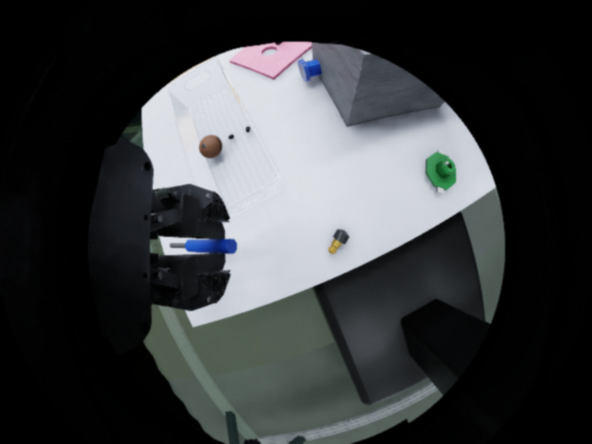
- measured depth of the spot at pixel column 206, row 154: 27.8 cm
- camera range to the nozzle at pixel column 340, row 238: 26.2 cm
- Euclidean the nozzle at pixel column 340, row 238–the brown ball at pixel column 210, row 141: 22.6 cm
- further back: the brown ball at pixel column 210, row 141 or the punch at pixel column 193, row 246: the brown ball
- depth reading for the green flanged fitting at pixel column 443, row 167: 24.4 cm
